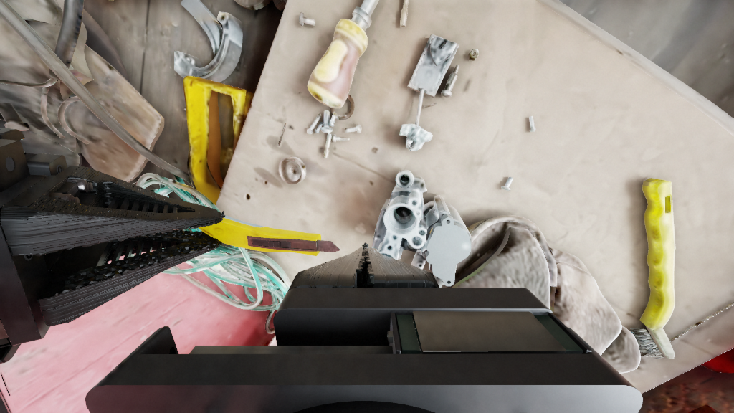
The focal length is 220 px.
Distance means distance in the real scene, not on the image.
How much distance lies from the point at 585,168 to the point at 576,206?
31mm

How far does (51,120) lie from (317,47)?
1.061 feet

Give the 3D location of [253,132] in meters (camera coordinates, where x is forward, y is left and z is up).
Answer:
(0.223, 0.117, 0.076)

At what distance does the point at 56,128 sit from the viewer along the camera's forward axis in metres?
0.253

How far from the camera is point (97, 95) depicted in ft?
0.809

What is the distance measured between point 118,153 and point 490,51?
0.460m

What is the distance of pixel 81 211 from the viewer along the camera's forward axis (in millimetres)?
102

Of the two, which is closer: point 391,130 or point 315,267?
point 315,267

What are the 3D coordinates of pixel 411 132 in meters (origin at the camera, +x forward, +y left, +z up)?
(0.172, -0.035, 0.059)

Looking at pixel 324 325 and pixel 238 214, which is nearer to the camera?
pixel 324 325

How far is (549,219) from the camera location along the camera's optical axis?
18.7 cm

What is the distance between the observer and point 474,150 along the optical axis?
0.184 metres

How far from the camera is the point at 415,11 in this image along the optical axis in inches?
6.54

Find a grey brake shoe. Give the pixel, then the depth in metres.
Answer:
(190, 64), 0.305 metres

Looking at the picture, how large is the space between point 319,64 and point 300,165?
88 millimetres

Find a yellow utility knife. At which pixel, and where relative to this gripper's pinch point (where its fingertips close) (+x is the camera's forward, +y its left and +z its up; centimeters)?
[264, 239], offset (1.0, 7.2, 0.9)

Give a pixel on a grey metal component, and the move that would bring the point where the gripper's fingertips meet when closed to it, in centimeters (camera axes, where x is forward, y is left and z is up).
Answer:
(453,246), offset (1.0, -6.2, 0.4)

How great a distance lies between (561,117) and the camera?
0.165 m

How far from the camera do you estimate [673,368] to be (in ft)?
0.656

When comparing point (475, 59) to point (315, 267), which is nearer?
point (315, 267)

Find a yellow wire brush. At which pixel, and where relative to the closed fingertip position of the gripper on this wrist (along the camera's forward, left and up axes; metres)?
(663, 281), offset (0.028, -0.235, -0.027)
